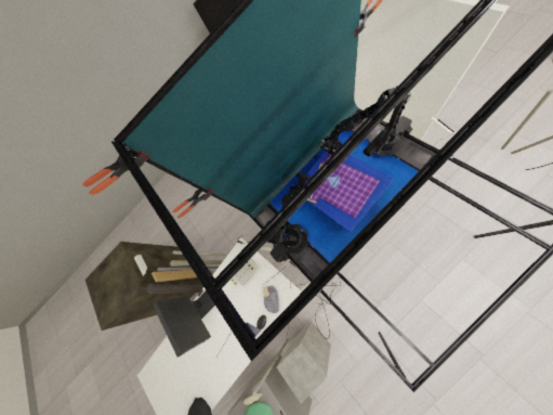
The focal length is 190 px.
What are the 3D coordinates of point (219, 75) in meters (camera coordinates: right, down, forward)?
(-0.210, -0.485, 0.707)

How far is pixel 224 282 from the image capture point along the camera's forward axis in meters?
0.39

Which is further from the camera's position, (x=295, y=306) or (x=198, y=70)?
(x=198, y=70)

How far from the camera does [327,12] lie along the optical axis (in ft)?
2.73

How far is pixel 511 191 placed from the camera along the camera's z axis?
1072mm

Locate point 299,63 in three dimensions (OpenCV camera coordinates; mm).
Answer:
(108, -682, 911)

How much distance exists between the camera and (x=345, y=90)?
4.298 feet

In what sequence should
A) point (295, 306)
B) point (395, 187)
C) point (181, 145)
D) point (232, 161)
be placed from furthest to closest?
1. point (395, 187)
2. point (232, 161)
3. point (181, 145)
4. point (295, 306)

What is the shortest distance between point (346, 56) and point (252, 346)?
1.41 m

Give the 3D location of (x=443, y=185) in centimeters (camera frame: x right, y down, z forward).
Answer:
(102.7, -13.3, 117.9)

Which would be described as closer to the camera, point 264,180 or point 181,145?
point 181,145

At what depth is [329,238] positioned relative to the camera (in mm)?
1323

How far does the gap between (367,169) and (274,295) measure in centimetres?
106.6

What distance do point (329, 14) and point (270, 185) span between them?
3.163 ft

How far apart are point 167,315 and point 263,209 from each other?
0.93 m

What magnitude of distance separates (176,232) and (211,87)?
57.0cm

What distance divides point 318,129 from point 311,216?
2.087 ft

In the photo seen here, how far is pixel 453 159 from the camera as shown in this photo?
1198 mm

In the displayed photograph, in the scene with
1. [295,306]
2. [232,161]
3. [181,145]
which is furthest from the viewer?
[232,161]

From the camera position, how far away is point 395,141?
1249 mm

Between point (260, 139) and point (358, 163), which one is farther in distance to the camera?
point (358, 163)

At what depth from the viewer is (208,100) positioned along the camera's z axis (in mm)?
741

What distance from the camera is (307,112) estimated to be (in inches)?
47.02
